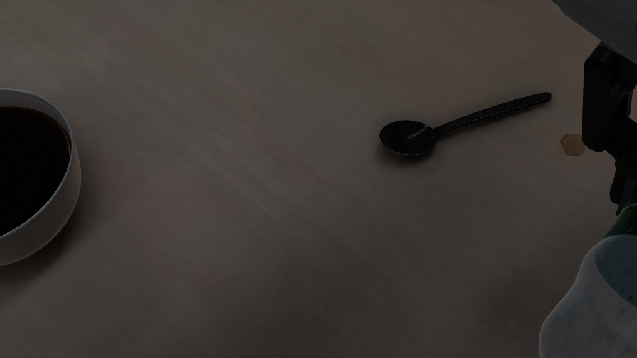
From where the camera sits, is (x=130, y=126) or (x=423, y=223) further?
(x=130, y=126)

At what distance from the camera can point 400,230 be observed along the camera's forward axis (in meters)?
0.512

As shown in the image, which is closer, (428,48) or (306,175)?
(306,175)

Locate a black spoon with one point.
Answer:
(422, 142)

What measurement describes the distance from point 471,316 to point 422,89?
0.168 m

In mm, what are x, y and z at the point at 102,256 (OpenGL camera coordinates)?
(-133, -48, -522)

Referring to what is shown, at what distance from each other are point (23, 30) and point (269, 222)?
265mm

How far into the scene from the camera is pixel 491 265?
1.618 feet

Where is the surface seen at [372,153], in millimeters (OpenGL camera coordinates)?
(35, 16, -546)

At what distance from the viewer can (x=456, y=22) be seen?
0.604m

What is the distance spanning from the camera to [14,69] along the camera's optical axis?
24.37 inches

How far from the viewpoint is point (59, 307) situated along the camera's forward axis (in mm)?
505

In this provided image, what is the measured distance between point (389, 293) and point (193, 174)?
15.3 cm

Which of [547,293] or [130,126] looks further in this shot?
[130,126]

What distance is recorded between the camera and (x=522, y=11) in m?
0.604

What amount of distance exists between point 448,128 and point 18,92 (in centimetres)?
27.1

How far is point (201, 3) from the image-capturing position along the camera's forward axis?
640 millimetres

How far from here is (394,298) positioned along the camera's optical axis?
1.600 ft
